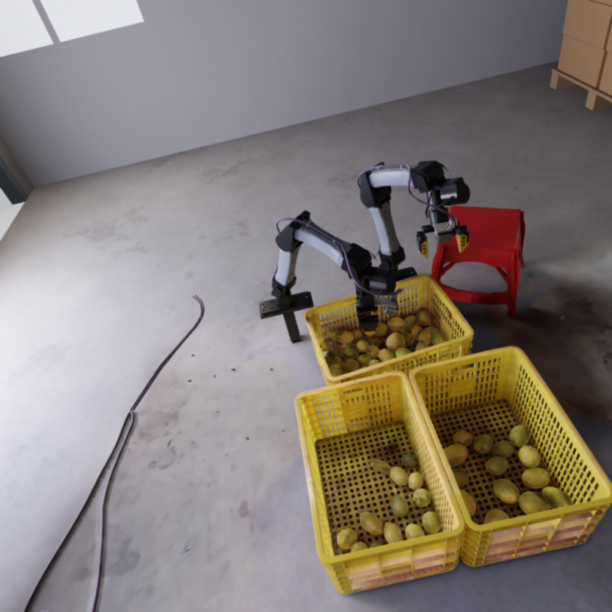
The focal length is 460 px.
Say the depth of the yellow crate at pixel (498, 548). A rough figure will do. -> 1.2 m
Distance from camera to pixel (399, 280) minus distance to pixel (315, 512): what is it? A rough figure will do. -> 0.6 m
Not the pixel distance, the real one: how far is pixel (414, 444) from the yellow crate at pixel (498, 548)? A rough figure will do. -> 0.4 m
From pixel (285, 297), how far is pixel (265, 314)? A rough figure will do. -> 0.1 m
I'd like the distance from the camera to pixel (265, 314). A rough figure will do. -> 1.8 m
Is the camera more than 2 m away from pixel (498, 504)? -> nope
